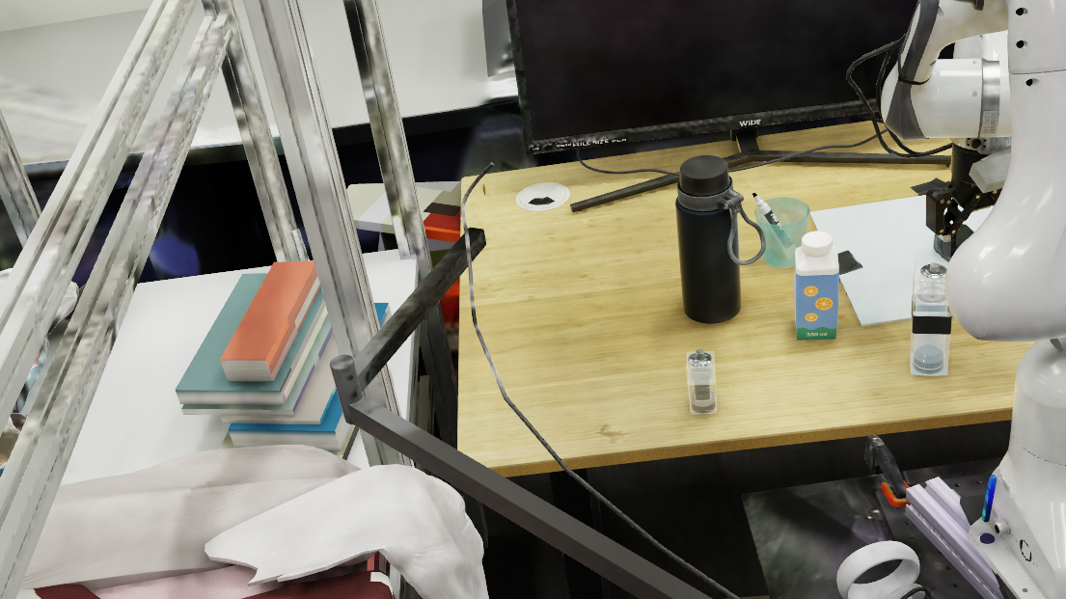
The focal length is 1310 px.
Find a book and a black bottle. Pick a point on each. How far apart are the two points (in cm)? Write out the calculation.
Book: at (302, 387), depth: about 185.4 cm
Black bottle: at (699, 279), depth: about 181.0 cm
Difference across the image: about 57.3 cm
Depth difference = 185.4 - 181.0 = 4.4 cm
Distance = sqrt(difference across the image^2 + depth difference^2) = sqrt(57.3^2 + 4.4^2) = 57.5 cm
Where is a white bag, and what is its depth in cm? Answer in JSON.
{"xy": [356, 515], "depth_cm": 147.3}
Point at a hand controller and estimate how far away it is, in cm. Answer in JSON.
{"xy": [859, 563], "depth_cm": 138.5}
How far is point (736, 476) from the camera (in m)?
2.66
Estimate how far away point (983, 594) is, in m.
1.41
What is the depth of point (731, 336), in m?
1.82
